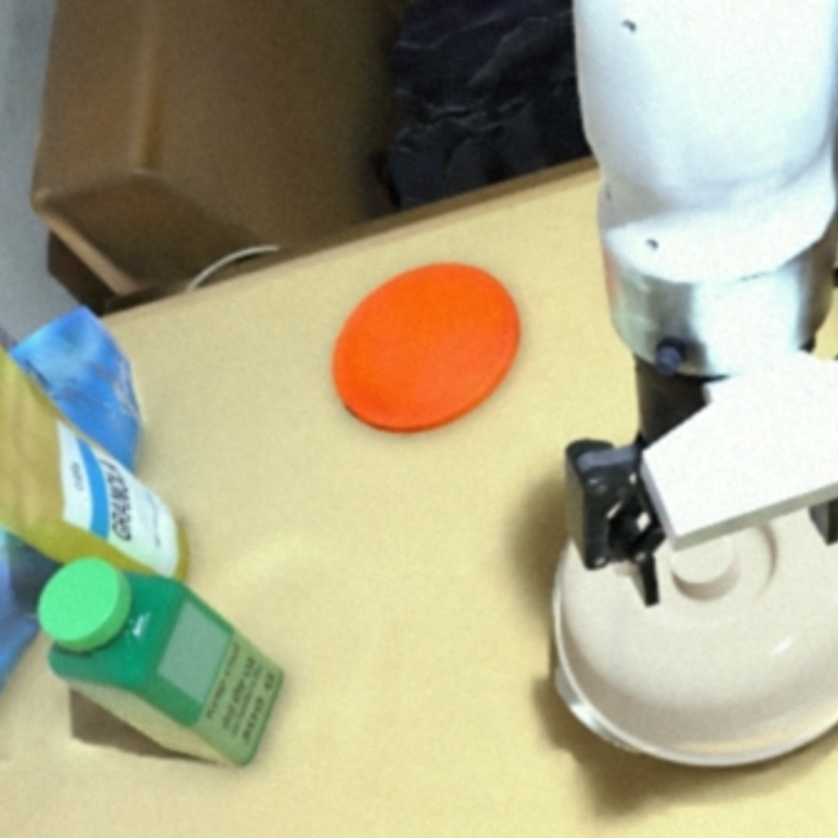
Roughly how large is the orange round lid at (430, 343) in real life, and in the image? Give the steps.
True size ≈ 15.6 cm
Opposite edges: (357, 417), (495, 280)
Size in pixels = sqrt((495 - 357)^2 + (417 - 280)^2) = 194 px
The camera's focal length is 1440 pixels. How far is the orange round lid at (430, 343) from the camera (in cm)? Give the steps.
Depth = focal length * true size / size in pixels = 1440 * 15.6 / 194 = 115.8 cm
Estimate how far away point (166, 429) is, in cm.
120.8
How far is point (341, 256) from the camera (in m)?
1.231
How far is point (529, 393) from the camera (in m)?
1.093
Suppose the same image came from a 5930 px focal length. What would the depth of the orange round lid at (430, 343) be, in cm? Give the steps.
Depth = focal length * true size / size in pixels = 5930 * 15.6 / 194 = 476.8 cm
